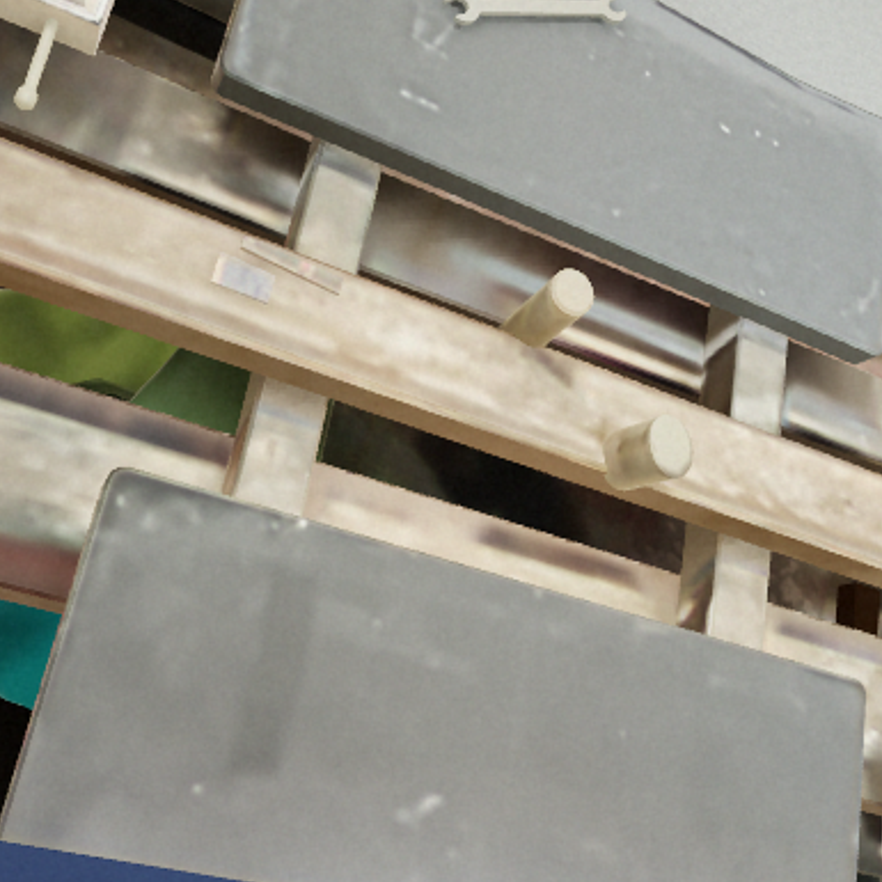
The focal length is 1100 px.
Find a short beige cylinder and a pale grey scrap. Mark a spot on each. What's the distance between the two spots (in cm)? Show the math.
Short beige cylinder: at (626, 459), depth ≈ 52.2 cm
Pale grey scrap: at (253, 287), depth ≈ 48.0 cm
Gap in the image plane ≈ 18.6 cm
Depth gap = 52.2 - 48.0 = 4.2 cm
Straight-line distance = √(gap in the image plane² + depth gap²) = √(18.6² + 4.2²) = 19.1 cm
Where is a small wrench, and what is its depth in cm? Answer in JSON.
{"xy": [493, 3], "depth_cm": 58.9}
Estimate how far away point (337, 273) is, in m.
0.502
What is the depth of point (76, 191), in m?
0.460
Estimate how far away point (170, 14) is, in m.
1.416
